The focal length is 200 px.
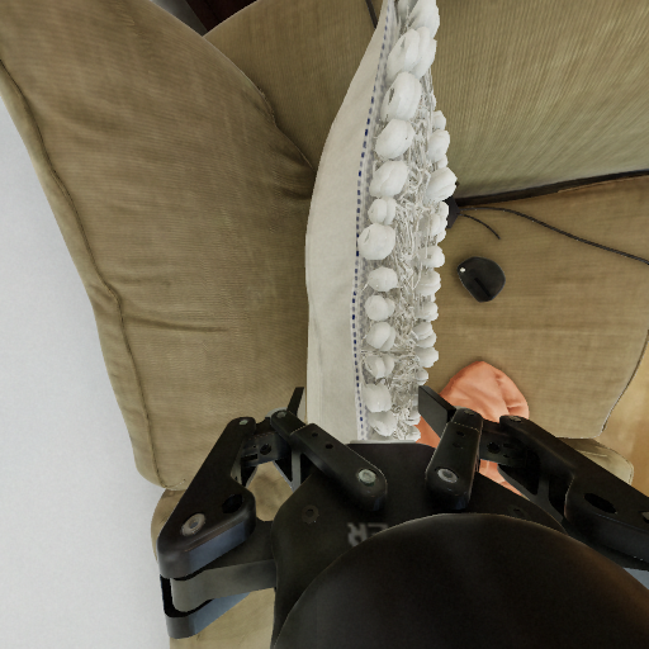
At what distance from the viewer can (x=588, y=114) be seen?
0.252 metres

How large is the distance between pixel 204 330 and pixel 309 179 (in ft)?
1.031

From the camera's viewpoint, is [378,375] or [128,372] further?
[128,372]

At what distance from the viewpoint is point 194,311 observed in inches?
10.95

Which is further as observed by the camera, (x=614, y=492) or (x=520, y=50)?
(x=520, y=50)

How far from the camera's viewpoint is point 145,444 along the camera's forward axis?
0.314 m

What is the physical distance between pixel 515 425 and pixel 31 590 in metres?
0.704

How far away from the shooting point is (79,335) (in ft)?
1.162

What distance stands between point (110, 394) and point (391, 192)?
589 millimetres

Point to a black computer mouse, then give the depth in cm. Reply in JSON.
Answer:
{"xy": [488, 278], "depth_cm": 41.4}

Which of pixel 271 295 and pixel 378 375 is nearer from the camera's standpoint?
pixel 378 375

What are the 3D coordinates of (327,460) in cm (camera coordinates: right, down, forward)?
(0.1, 4.8, 6.9)

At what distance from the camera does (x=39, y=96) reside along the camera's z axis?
20.0 centimetres

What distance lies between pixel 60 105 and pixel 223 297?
0.792 ft

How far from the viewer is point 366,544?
0.110ft

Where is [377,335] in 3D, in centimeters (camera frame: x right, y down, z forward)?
(3.0, 0.6, 11.1)

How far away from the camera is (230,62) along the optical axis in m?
0.247

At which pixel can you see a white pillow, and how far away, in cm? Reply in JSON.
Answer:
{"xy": [366, 247], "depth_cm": 10.7}

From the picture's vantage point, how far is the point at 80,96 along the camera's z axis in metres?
0.204
